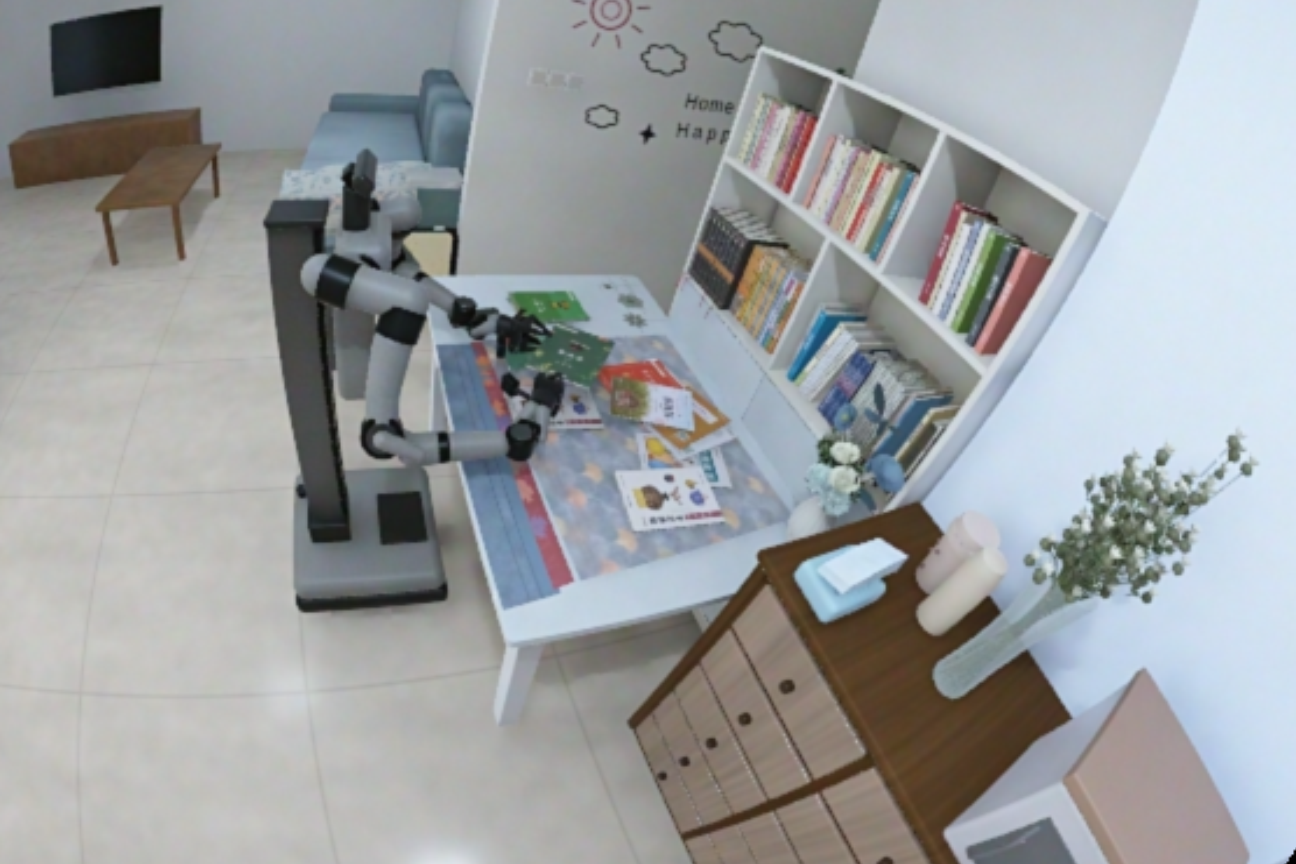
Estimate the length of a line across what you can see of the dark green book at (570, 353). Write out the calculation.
Physical span ≈ 16.4 cm
Endpoints: (540, 343), (601, 365)
Span in the image = √((601 - 540)² + (365 - 343)²) = 65 px
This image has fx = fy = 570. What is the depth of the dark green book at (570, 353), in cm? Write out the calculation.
Distance from the camera = focal length · physical span / span in the image = 570 · 16.4 / 65 = 143.8 cm
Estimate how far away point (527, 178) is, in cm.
262.5
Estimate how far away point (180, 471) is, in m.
1.723
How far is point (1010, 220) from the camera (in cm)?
104.6
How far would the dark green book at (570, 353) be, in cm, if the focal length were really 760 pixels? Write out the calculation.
Distance from the camera = focal length · physical span / span in the image = 760 · 16.4 / 65 = 191.8 cm
